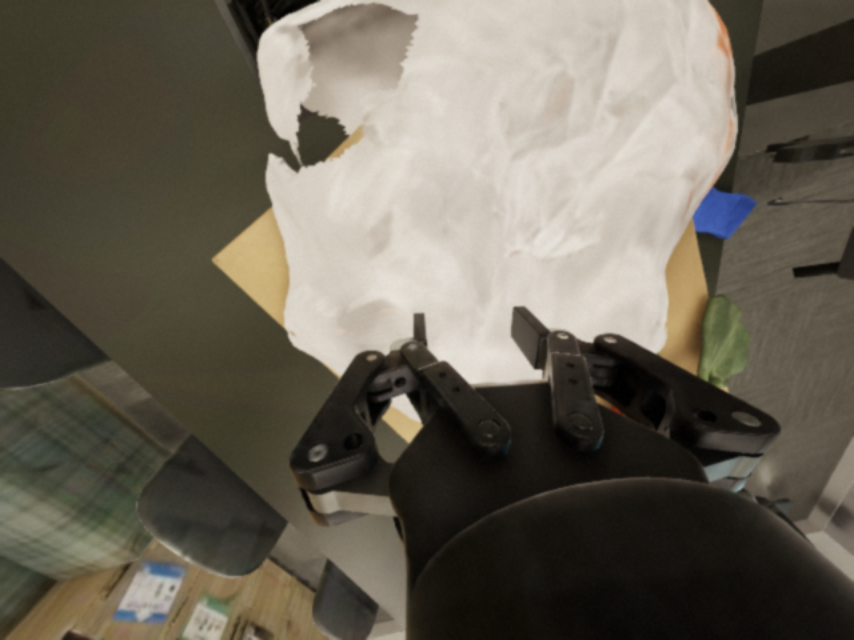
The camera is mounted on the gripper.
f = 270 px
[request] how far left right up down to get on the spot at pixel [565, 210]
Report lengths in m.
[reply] 0.069 right / 0.064 up
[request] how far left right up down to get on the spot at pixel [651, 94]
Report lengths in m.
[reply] 0.100 right / 0.124 up
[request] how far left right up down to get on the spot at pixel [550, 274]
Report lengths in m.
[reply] 0.070 right / 0.018 up
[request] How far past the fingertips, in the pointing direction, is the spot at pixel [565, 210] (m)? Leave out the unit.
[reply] 0.037
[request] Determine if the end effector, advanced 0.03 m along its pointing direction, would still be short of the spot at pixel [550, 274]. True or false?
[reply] True
